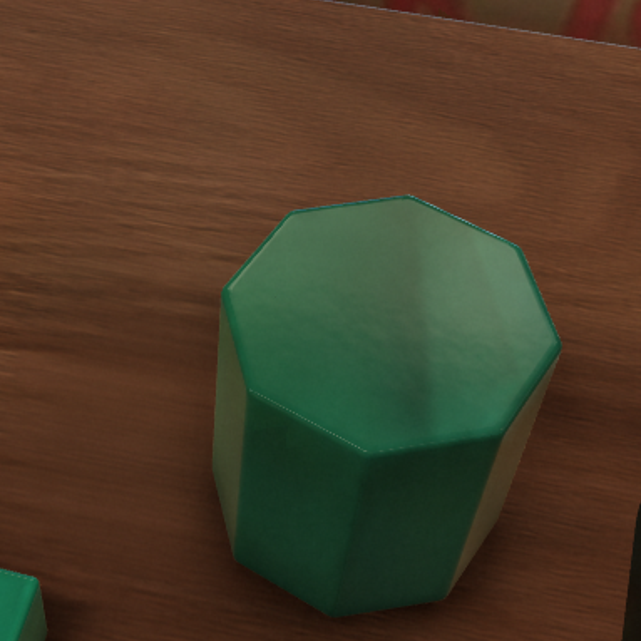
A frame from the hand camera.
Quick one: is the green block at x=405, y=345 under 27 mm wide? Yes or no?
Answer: No
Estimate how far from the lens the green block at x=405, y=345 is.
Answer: 165 mm
